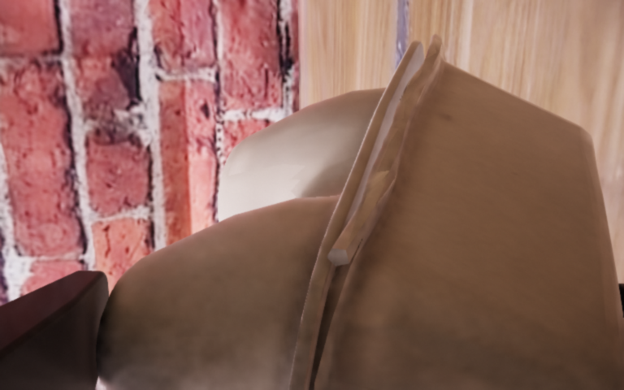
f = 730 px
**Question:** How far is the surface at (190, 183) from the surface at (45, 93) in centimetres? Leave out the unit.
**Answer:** 16.5

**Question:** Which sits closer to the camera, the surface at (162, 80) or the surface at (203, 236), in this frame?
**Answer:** surface at (203, 236)

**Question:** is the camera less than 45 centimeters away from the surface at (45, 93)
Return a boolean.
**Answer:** False

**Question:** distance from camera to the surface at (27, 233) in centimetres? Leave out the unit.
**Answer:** 70.8

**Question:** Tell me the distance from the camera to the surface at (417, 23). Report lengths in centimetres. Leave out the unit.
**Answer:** 42.1

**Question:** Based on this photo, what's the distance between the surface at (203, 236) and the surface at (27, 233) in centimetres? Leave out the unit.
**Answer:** 66.4

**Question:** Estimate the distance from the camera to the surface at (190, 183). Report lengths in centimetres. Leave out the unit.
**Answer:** 74.8

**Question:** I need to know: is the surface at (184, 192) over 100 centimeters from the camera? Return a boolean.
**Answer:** False

